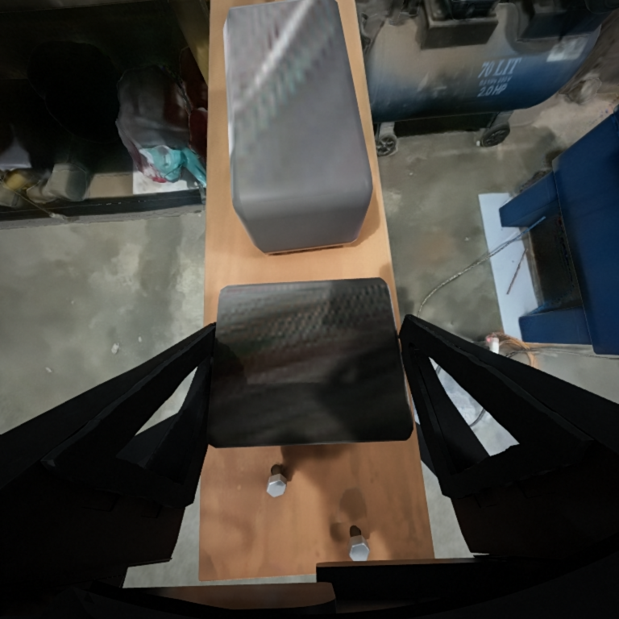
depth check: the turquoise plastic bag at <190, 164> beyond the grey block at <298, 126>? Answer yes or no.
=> Yes.
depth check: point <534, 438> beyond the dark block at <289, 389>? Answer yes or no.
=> No.
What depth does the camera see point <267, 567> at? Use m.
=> It's roughly 0.112 m from the lens.
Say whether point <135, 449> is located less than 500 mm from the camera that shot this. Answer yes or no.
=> Yes.
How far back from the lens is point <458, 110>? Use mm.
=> That's 908 mm.
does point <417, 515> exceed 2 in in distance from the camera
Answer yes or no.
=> Yes.
